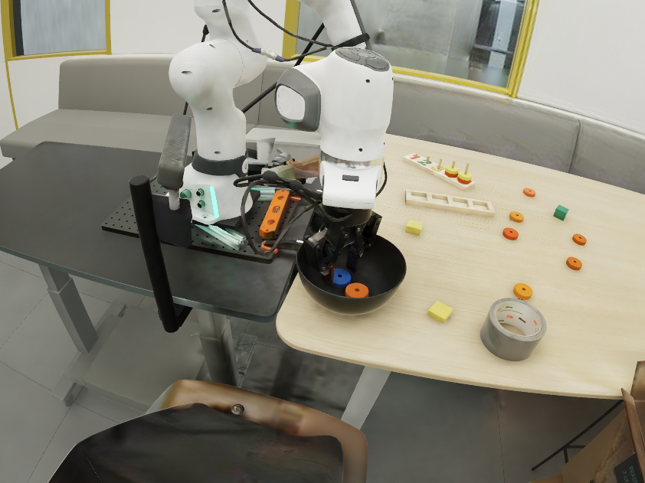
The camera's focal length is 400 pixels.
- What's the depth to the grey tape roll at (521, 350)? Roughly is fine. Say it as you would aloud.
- fifty-one centimetres
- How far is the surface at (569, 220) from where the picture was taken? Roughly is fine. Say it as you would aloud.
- eighty-nine centimetres
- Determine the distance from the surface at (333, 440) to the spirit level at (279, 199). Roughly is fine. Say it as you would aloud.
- fifty-nine centimetres
